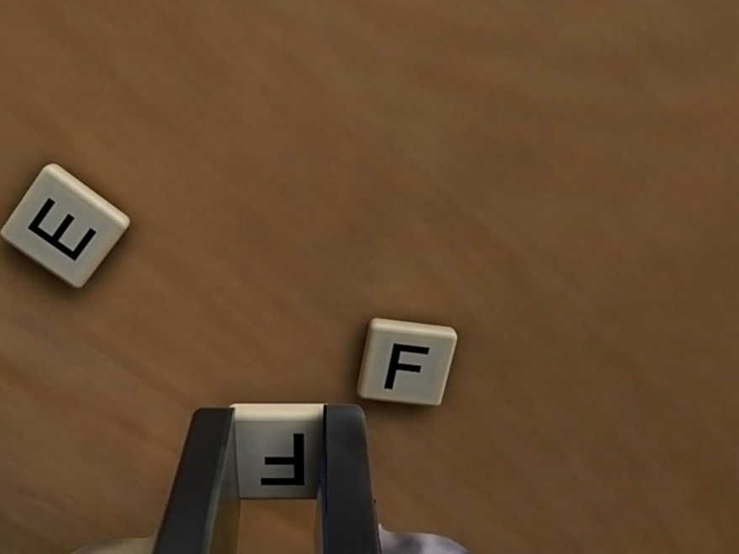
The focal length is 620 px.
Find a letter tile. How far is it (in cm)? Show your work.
Position in the image: (387, 376)
Endpoints: (363, 357), (449, 368)
Size in pixels = sqrt((449 - 363)^2 + (368 - 357)^2) = 87 px
Physical size: about 1.9 cm
Distance from the camera = focal length * physical size / size in pixels = 620 * 1.9 / 87 = 13.5 cm
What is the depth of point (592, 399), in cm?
14.3
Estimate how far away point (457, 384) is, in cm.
14.1
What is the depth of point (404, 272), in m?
0.13
